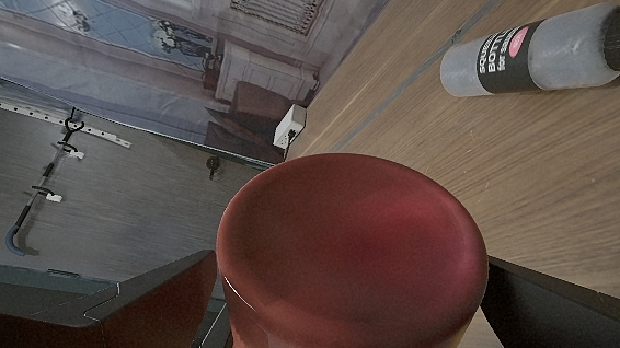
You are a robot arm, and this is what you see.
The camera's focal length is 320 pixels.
spatial distance the red cup at pixel <383, 238> to the white power outlet box at pixel <285, 140>:
94.4 centimeters
the clear grey bottle at pixel <577, 44> measured width:
6.3 centimeters
the clear grey bottle at pixel <577, 44> longest dimension:
15.1 centimeters
